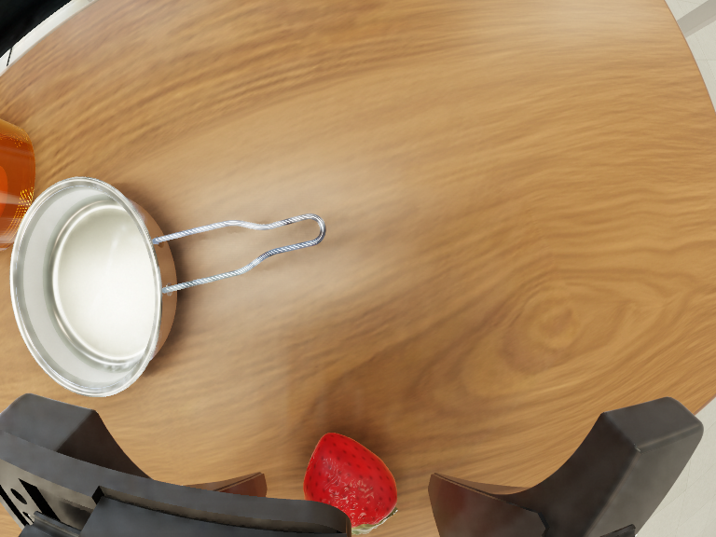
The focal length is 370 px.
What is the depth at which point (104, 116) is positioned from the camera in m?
0.14

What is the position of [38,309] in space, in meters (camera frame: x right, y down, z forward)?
(-0.164, 0.021, 0.136)

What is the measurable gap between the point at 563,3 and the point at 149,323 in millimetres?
281

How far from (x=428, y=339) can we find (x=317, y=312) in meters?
0.05

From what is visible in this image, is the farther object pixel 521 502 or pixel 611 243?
pixel 611 243

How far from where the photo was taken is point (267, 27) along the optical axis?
0.15 meters

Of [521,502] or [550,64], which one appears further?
[550,64]

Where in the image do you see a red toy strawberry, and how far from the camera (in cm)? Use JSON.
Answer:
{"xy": [368, 493], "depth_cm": 12.3}

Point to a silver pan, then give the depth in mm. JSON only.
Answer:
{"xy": [101, 304], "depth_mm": 150}

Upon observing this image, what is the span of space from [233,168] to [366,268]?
7.3 cm

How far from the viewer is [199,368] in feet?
0.51

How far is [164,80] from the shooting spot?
0.478ft

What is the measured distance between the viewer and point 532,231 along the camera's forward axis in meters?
0.15

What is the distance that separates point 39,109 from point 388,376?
0.25m

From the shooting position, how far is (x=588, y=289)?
0.515 ft

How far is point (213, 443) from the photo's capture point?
156mm

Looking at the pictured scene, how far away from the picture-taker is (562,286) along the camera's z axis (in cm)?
15.6

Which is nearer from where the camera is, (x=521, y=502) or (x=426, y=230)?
(x=521, y=502)

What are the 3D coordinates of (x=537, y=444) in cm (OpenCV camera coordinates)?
(9.4, 9.2, 16.1)
